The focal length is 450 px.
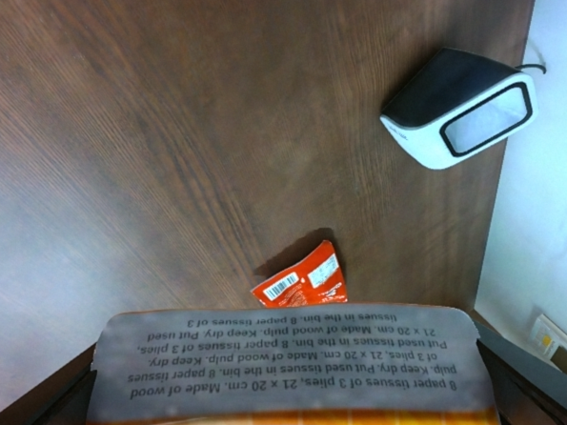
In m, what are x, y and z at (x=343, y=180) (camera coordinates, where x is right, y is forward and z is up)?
(0.067, 0.500, 0.036)

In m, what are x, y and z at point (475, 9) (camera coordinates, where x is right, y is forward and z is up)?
(0.186, 0.435, 0.198)

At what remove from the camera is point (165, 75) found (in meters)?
0.319

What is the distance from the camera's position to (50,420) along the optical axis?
63 millimetres

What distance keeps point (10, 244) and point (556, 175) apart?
2.045 ft

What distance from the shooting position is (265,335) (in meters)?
0.082

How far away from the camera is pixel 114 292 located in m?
0.428

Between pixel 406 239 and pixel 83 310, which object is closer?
pixel 83 310

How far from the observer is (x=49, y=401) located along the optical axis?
2.58 inches

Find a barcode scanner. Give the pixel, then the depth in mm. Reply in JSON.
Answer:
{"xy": [489, 90], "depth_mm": 391}

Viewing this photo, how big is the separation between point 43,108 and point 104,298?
0.667 ft

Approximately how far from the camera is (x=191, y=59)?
1.052ft

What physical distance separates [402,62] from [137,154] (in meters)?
0.262

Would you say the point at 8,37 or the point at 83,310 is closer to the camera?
the point at 8,37

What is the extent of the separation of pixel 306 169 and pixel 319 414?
1.289 feet

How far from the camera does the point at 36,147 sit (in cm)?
30.4

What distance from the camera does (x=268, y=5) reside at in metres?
0.325
